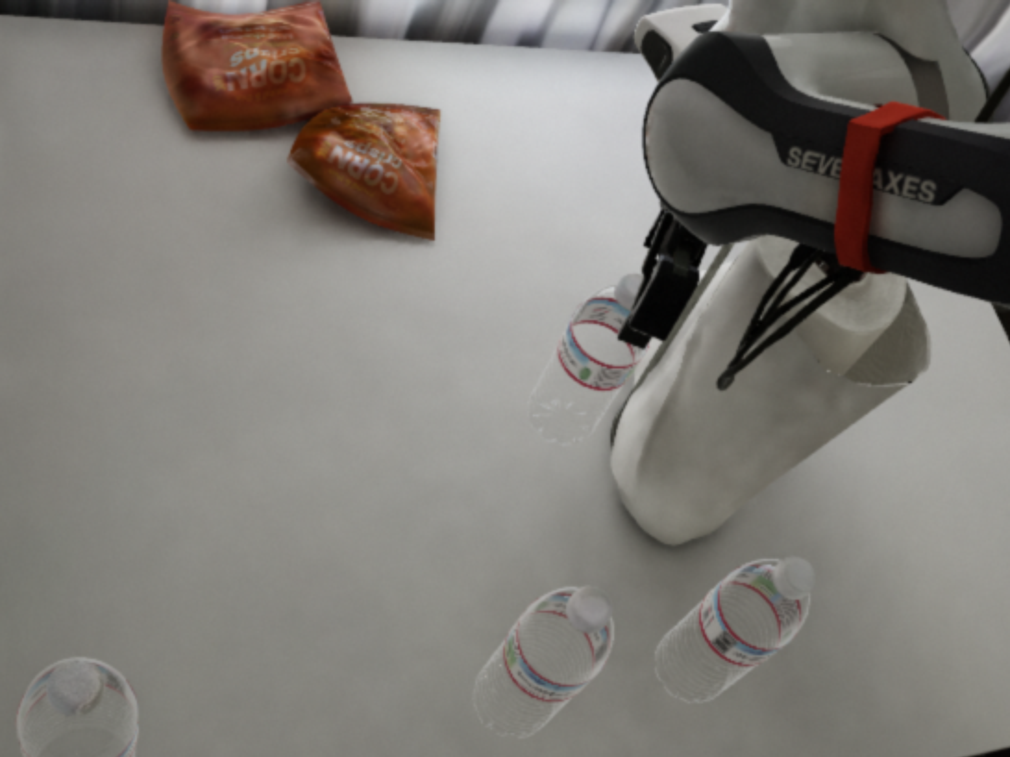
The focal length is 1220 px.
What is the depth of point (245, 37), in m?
1.10
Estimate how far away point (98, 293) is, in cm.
97.7
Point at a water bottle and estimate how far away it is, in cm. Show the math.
Pixel: (711, 630)
Opposite edges: (702, 601), (757, 664)
Size in pixels = √((757 − 702)² + (664 − 601)²) = 84 px
Actual size ≈ 6.0 cm
Depth = focal length × actual size / size in pixels = 1220 × 6.0 / 84 = 87.1 cm
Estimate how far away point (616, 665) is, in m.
0.96
